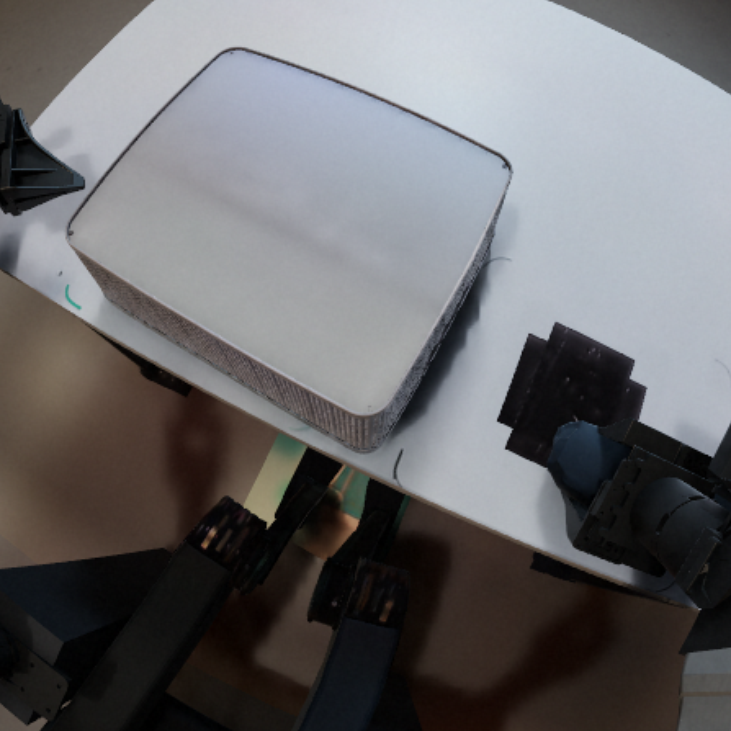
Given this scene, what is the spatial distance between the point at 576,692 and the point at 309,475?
86.4 centimetres

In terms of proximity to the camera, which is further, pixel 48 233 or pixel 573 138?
pixel 573 138

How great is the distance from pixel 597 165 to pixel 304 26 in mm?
440

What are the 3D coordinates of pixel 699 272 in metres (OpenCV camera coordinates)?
(0.401, -0.109, 0.544)

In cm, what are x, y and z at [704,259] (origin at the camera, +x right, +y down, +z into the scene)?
(41.5, -12.7, 54.9)

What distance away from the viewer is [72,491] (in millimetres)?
1179

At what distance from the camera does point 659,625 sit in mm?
1119

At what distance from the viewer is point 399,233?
1.328 feet

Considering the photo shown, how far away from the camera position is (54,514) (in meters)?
1.16

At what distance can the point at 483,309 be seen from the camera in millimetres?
522

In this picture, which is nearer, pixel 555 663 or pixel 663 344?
pixel 663 344

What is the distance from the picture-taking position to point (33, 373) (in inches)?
49.45

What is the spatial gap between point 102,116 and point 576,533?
71.6 cm

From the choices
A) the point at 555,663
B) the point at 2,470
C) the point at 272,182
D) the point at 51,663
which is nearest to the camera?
the point at 272,182

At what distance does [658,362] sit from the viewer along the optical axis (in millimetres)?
512

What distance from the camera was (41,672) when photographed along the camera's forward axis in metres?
0.46

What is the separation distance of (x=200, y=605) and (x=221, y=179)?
50.8cm
